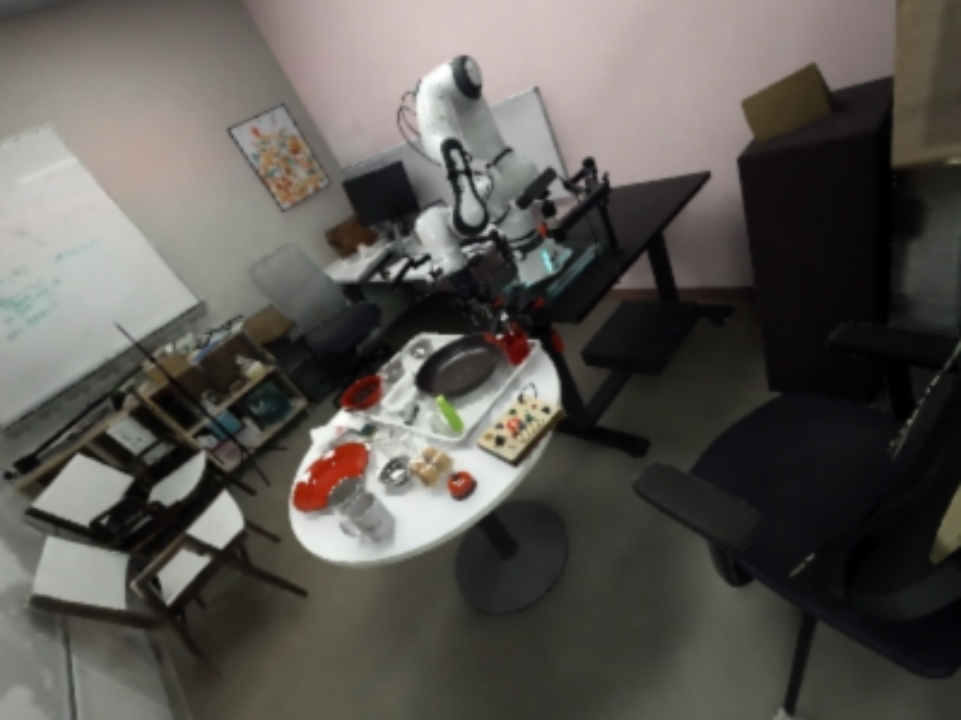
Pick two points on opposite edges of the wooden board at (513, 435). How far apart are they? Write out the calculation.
Physical size: about 20.0 cm
Edges: (494, 455), (547, 402)
Size in the image = sqrt((547 - 494)^2 + (455 - 402)^2) = 75 px
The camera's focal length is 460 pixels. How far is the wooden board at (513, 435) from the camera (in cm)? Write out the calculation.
Distance from the camera = focal length * physical size / size in the image = 460 * 20.0 / 75 = 122.7 cm
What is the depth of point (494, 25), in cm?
223.3
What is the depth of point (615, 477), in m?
1.892
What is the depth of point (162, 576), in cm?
205.1
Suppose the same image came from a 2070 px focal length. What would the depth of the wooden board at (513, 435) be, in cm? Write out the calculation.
Distance from the camera = focal length * physical size / size in the image = 2070 * 20.0 / 75 = 552.0 cm
